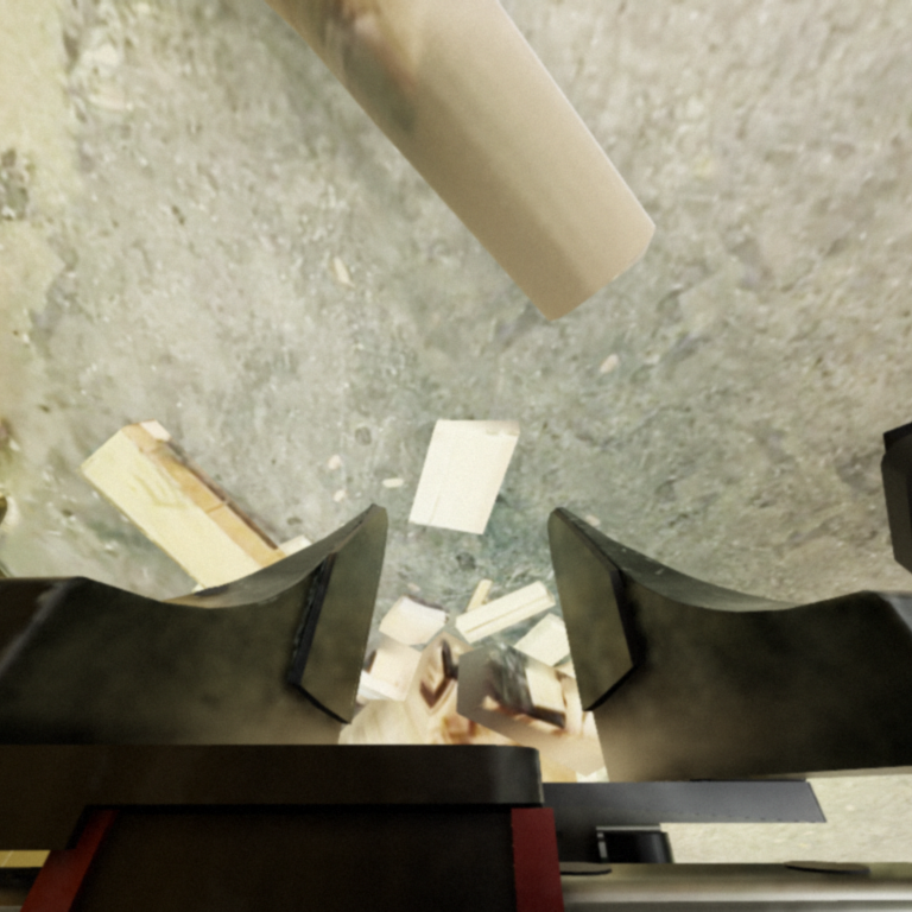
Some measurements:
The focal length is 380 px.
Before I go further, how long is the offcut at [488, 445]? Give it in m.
I'd say 0.051 metres.

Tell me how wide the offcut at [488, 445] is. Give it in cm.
It measures about 3.2 centimetres.

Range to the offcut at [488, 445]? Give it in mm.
Approximately 151 millimetres.

